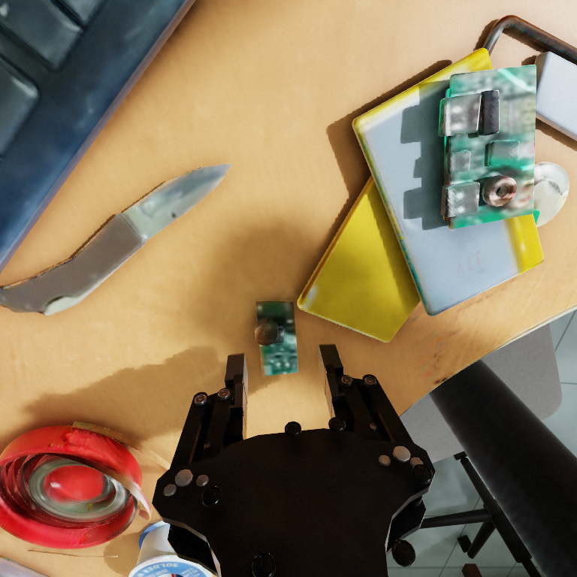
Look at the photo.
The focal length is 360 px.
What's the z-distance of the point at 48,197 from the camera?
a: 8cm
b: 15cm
b
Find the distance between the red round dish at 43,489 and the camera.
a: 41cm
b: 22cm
b
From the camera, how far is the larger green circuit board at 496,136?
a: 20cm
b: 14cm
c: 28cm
b
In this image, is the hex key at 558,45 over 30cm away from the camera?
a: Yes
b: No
b
